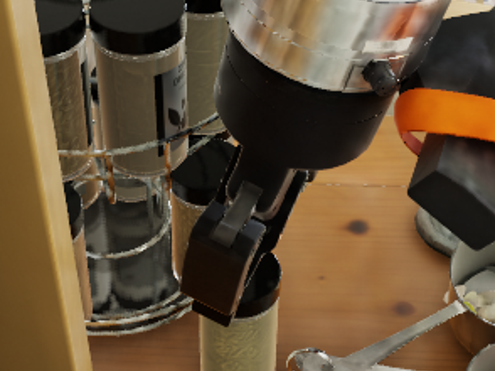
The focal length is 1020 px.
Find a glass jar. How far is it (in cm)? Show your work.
Location: (226, 356)
Edges: (200, 352), (276, 352)
Span in the image = 276 - 200 = 76 px
Actual span: about 4.2 cm
Distance from the camera = focal length * actual span / span in the image = 1020 * 4.2 / 76 = 56.4 cm
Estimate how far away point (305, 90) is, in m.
0.403
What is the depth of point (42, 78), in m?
0.249
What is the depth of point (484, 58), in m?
0.423
